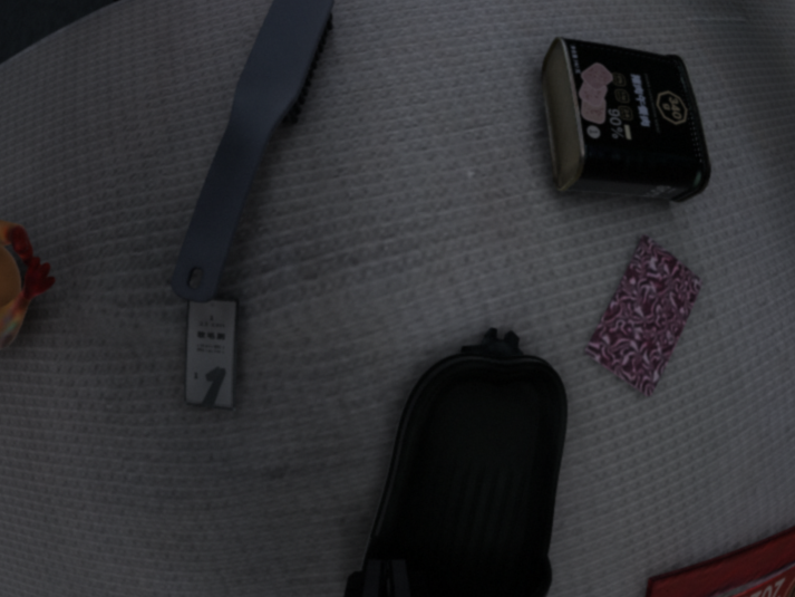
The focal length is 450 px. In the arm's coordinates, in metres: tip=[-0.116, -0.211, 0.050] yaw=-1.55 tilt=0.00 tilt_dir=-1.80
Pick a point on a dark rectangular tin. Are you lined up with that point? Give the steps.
Dark rectangular tin: pixel (622, 150)
Where the gripper would land: (386, 522)
Error right in the image ~ 0.131 m
Error up in the image ~ 0.196 m
Image right, in the arm's axes = (cos(yaw), sin(yaw)) = (cos(-1.55), sin(-1.55)) = (0.021, -1.000)
Image up, in the arm's axes = (-sin(yaw), cos(yaw)) = (1.000, 0.021)
Move = error right * image right + error up * image up = 0.131 * (0.021, -1.000) + 0.196 * (1.000, 0.021) = (0.199, -0.127) m
Goal = tip + move = (-0.116, -0.211) + (0.199, -0.127) = (0.083, -0.338) m
Length of the move = sqrt(0.199**2 + (-0.127)**2) = 0.236 m
Lined up (within 0.02 m)? 0.236 >= 0.02, so no
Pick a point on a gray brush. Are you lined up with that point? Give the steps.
Gray brush: pixel (246, 140)
Where the gripper would land: (386, 522)
Error right in the image ~ -0.075 m
Error up in the image ~ 0.204 m
Image right, in the arm's axes = (cos(yaw), sin(yaw)) = (cos(-1.55), sin(-1.55)) = (0.021, -1.000)
Image up, in the arm's axes = (-sin(yaw), cos(yaw)) = (1.000, 0.021)
Move = error right * image right + error up * image up = -0.075 * (0.021, -1.000) + 0.204 * (1.000, 0.021) = (0.202, 0.079) m
Goal = tip + move = (-0.116, -0.211) + (0.202, 0.079) = (0.086, -0.132) m
Length of the move = sqrt(0.202**2 + 0.079**2) = 0.217 m
Lined up (within 0.02 m)? 0.217 >= 0.02, so no
